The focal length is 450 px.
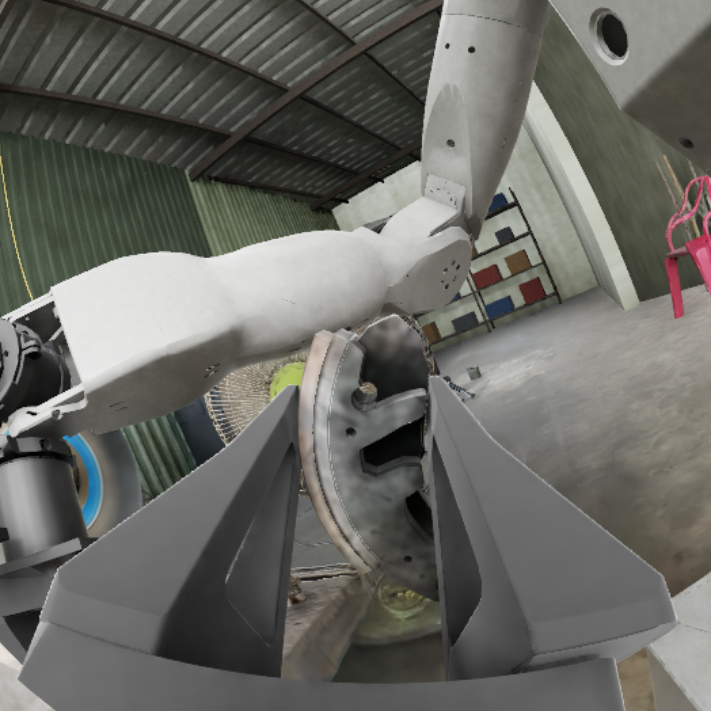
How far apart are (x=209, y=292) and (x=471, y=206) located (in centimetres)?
31.1

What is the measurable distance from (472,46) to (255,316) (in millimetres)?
336

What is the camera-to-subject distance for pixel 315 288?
0.348 m

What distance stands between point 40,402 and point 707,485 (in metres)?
1.202

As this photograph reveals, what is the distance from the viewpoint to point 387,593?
0.937 meters

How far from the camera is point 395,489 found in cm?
10.9

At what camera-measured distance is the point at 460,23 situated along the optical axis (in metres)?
0.350

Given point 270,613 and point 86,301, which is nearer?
point 270,613

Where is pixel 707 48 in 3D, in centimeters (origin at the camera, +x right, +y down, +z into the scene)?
(14.3, -12.4, 10.9)

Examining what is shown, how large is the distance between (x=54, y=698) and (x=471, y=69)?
19.23 inches

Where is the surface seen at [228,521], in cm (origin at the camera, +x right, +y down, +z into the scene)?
(-1.9, 2.5, 6.3)

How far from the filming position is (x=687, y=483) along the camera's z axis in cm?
85.2

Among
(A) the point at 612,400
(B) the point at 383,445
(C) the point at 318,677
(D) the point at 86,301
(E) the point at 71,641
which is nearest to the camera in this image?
(E) the point at 71,641

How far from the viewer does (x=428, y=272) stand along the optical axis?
0.455m

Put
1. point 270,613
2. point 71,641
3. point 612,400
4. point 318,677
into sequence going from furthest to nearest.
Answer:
point 612,400
point 318,677
point 270,613
point 71,641

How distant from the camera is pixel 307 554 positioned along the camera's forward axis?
1.536 metres

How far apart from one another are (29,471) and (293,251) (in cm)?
25.1

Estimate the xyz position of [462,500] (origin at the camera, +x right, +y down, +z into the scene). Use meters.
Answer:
(0.017, 0.024, 0.070)

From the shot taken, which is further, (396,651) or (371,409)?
(396,651)

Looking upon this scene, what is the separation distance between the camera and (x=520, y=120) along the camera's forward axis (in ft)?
1.343

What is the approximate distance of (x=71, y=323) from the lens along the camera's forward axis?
246mm

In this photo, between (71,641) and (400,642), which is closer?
(71,641)

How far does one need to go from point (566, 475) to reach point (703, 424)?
46.7 cm
